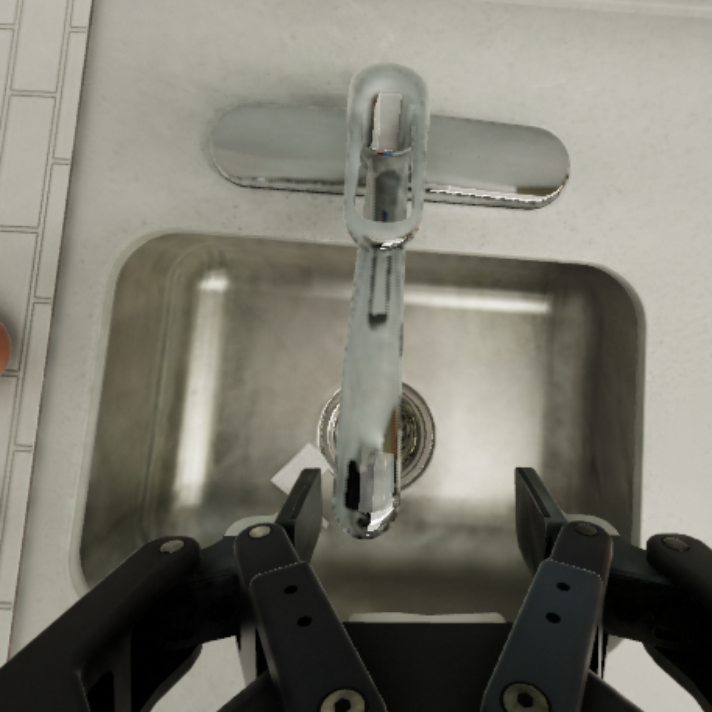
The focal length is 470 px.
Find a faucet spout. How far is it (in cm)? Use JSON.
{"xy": [360, 451], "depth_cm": 17.4}
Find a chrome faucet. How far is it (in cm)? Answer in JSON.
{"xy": [387, 91], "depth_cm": 23.3}
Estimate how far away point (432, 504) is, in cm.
46.1
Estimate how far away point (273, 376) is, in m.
0.47
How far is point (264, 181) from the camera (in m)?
0.33
